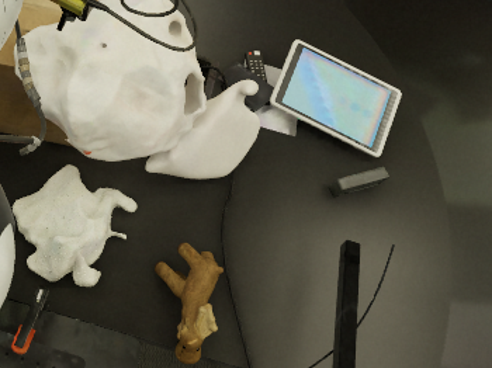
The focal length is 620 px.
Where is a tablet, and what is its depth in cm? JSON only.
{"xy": [328, 104], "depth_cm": 147.4}
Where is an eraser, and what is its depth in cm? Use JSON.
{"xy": [383, 174], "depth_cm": 140.7}
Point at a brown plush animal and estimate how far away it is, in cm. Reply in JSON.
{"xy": [198, 276], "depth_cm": 118.5}
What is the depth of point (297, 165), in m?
1.441
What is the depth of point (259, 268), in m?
1.296
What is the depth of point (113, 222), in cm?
128.8
